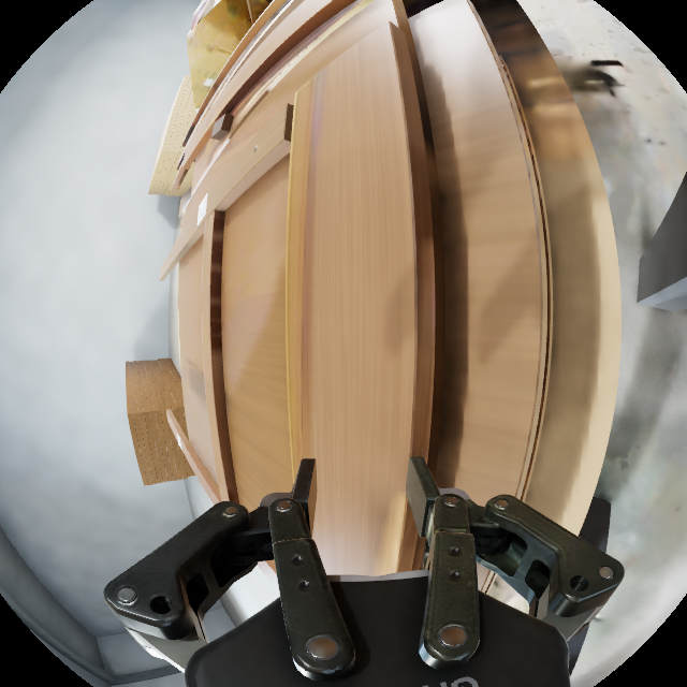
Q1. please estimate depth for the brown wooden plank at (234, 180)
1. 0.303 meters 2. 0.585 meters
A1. 1

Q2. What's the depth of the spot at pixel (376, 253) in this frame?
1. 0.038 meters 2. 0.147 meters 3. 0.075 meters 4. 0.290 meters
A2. 2

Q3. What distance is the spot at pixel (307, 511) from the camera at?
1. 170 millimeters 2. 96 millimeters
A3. 2

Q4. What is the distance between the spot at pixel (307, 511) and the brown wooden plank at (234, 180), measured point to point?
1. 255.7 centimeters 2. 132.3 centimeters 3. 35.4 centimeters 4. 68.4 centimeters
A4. 3

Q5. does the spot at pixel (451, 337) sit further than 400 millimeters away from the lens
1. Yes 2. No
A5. 2

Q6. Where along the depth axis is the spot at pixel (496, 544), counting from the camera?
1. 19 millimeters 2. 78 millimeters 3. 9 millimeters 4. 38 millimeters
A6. 2

